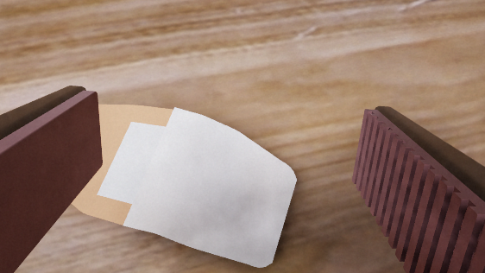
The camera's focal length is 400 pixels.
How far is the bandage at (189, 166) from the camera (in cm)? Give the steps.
True span ≈ 5.1 cm
Edges: (168, 238), (205, 116)
Span in pixels = sqrt((205 - 168)^2 + (238 - 116)^2) = 127 px
Distance from the camera = focal length * true span / span in pixels = 400 * 5.1 / 127 = 16.1 cm
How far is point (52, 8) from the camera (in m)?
0.182
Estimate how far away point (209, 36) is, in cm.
18.4
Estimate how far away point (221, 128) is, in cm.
16.5
